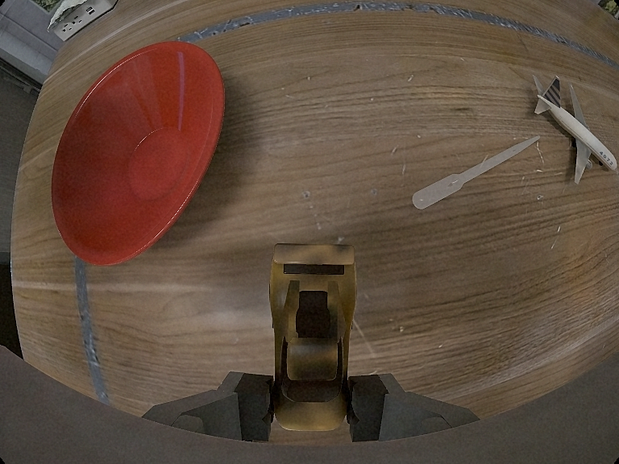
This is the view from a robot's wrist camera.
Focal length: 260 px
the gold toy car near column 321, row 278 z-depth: 0.071 meters
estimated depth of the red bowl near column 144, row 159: 0.184 meters
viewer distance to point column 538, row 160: 0.162 meters
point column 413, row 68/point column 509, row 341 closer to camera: point column 509, row 341
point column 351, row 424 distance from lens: 0.065 meters
